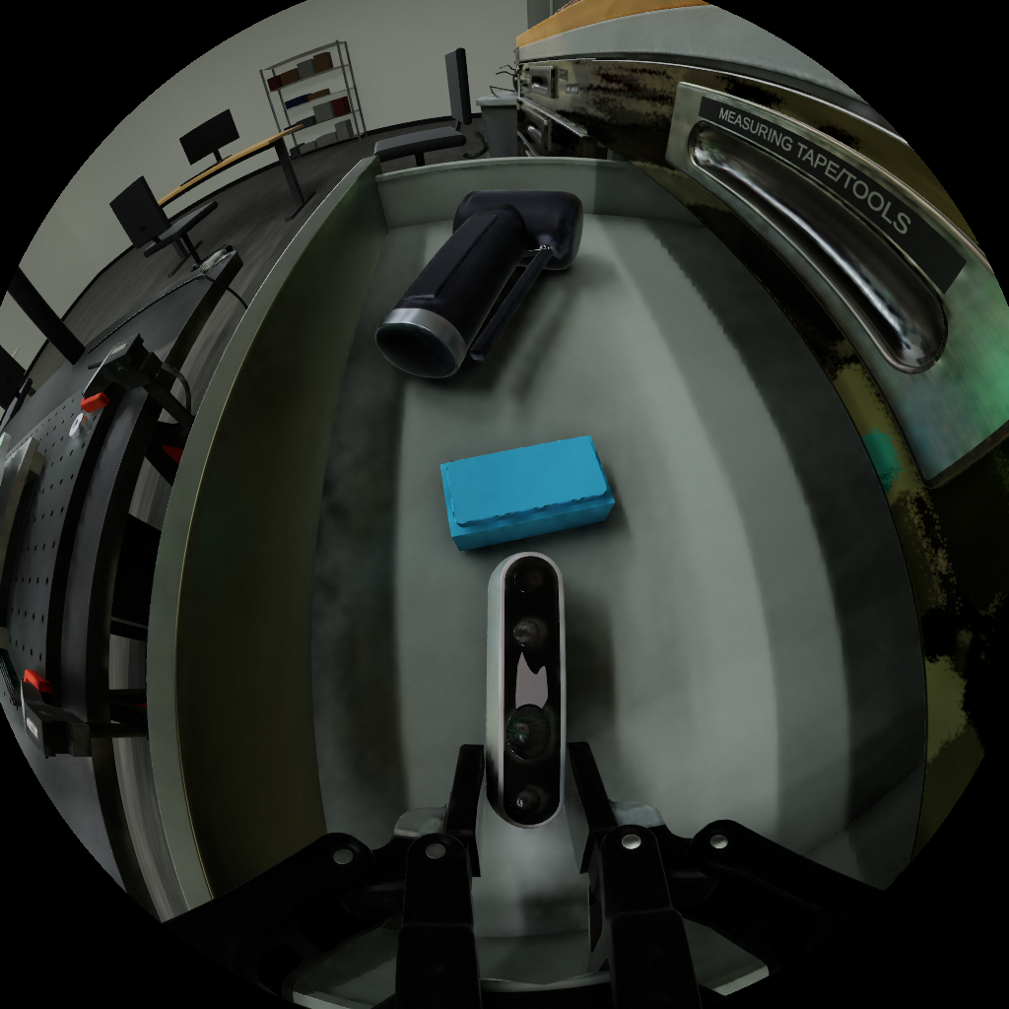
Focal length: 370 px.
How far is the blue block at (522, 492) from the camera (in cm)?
14.2
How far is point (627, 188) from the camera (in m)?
0.25
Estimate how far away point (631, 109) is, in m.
0.14
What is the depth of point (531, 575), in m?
0.11
